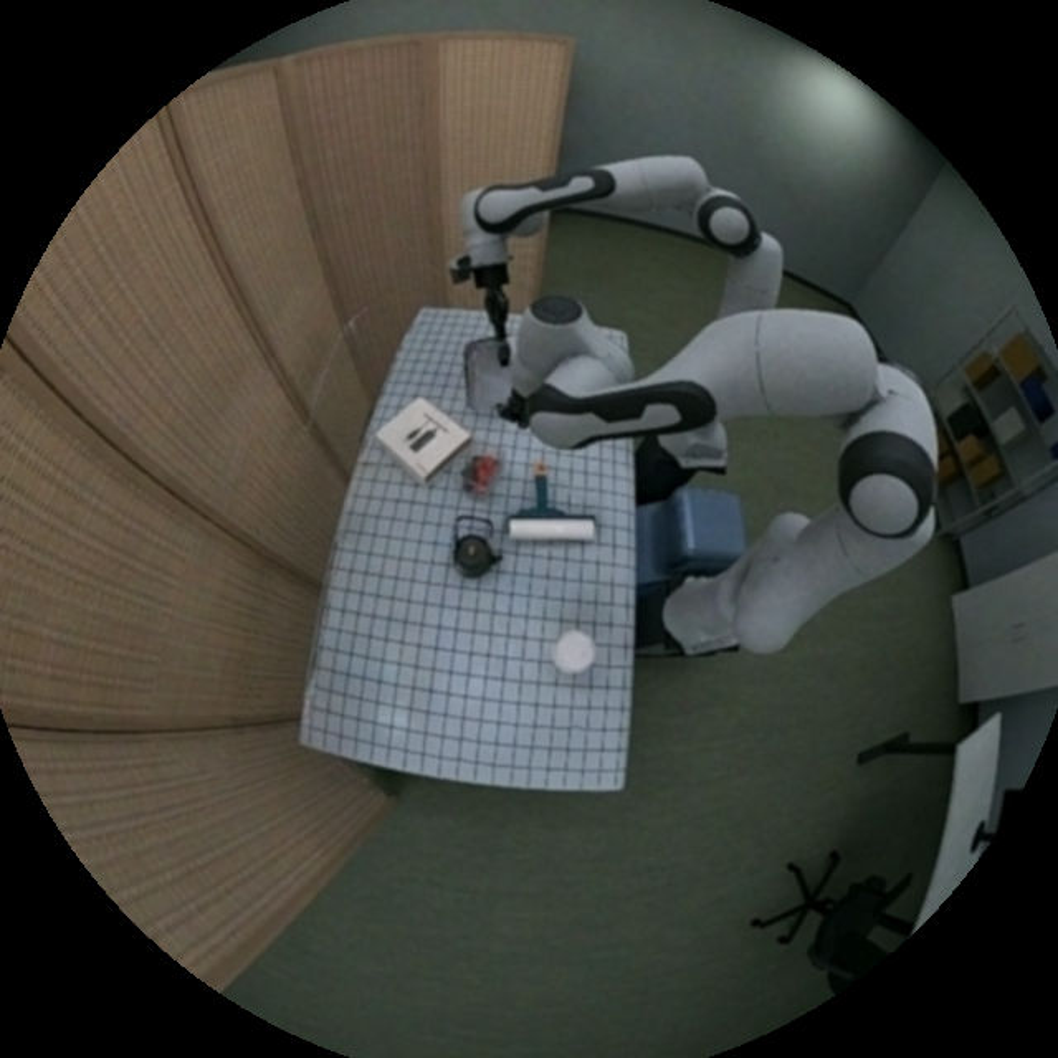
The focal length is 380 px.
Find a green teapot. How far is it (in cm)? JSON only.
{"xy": [473, 572], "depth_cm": 80.6}
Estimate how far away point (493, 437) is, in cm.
98.4
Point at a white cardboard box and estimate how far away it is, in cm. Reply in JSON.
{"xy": [420, 422], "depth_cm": 93.0}
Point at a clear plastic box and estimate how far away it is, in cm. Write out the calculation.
Pixel: (485, 458)
Endpoints: (466, 495), (491, 444)
Apparent size = sqrt((491 - 466)^2 + (495 - 444)^2) = 57 px
Actual size ≈ 13.2 cm
Depth = focal length * actual size / apparent size = 380 * 13.2 / 57 = 88.0 cm
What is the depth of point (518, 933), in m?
1.00
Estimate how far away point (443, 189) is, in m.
1.07
